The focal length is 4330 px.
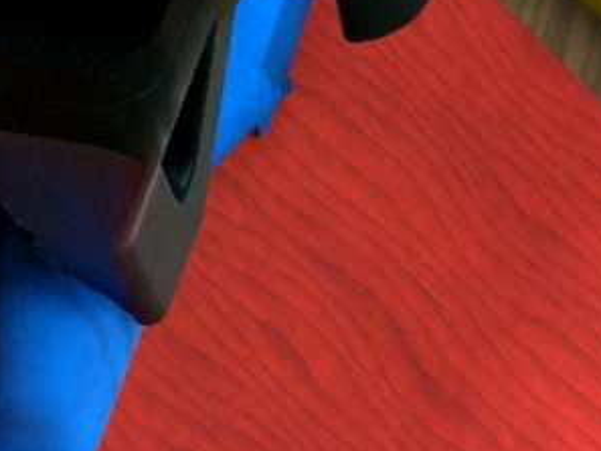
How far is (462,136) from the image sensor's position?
832 mm

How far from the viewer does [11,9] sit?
33.4cm

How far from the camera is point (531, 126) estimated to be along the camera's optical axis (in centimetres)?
84.4

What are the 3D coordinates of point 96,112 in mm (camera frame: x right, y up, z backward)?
(-16, 9, -334)

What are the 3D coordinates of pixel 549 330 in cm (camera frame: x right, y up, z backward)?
(4.8, -2.0, -83.0)

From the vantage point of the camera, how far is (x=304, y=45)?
815 mm

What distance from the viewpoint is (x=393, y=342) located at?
2.643 ft

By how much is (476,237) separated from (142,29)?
1.633 ft

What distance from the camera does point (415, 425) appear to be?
2.633ft

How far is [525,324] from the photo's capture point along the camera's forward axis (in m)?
0.827

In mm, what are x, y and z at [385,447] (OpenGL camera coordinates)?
(16, -41, -797)

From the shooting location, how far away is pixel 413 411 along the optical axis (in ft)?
2.636

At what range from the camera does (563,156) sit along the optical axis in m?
0.847

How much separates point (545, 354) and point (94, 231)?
462 mm
